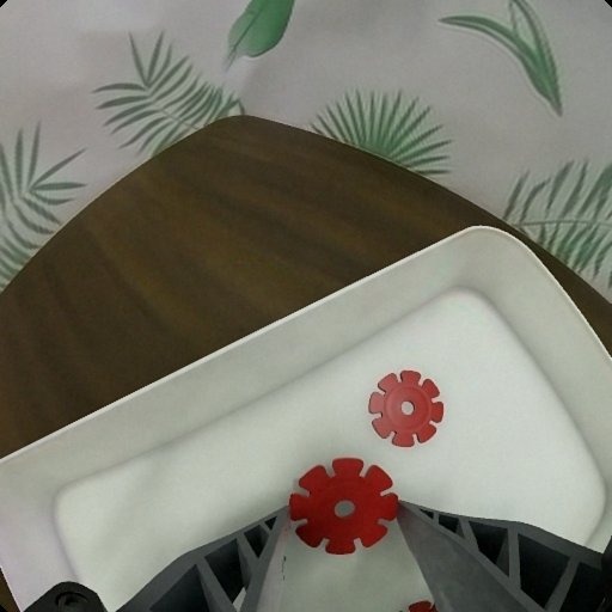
(1) Find which of the surface at <459, 433> and the red snowflake block located at <318, 496> lies farther from the camera.
Solution: surface at <459, 433>
(2) How far back from the lens is the surface at <81, 294>? (in centimeters)
Solution: 14.2
(3) how far is the red snowflake block located at <318, 496> from the surface at <459, 433> in real life
(in centimeters)
Solution: 6.9
